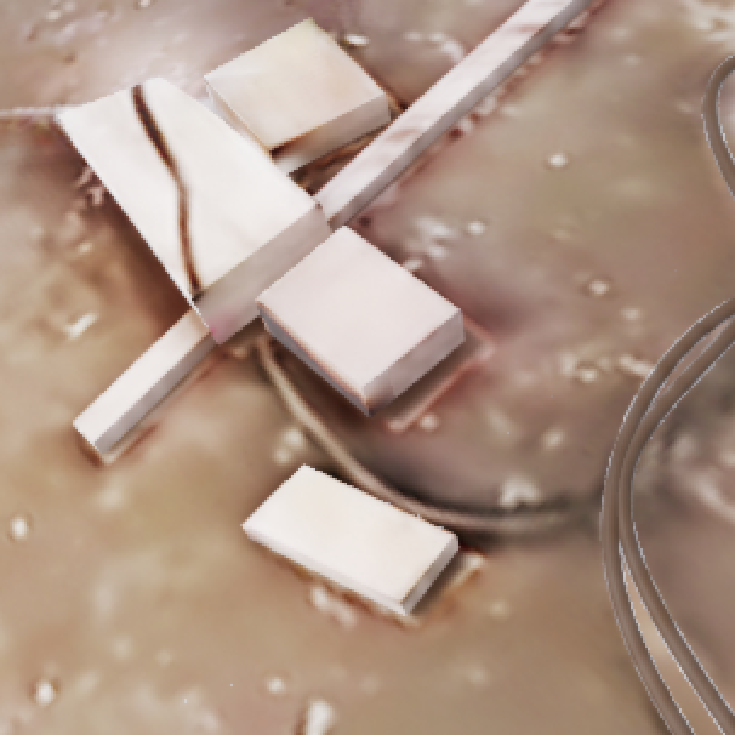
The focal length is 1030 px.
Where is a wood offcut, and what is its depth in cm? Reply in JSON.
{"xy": [340, 338], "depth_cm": 41.8}
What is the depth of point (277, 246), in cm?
44.4
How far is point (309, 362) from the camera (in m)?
0.44
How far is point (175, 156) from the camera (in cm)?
48.5
